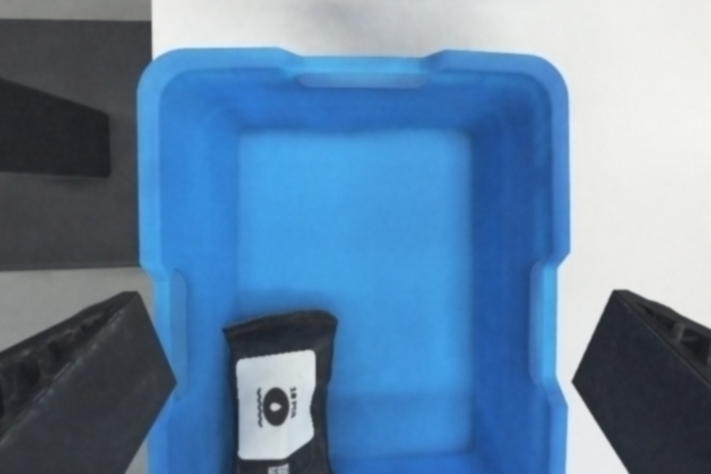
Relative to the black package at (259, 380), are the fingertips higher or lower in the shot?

higher

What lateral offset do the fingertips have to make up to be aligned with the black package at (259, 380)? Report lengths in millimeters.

left: 75 millimeters

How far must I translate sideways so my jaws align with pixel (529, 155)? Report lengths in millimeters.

right: 100 millimeters

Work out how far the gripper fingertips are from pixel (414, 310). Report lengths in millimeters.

193 millimeters

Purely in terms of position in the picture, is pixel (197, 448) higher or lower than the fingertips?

lower

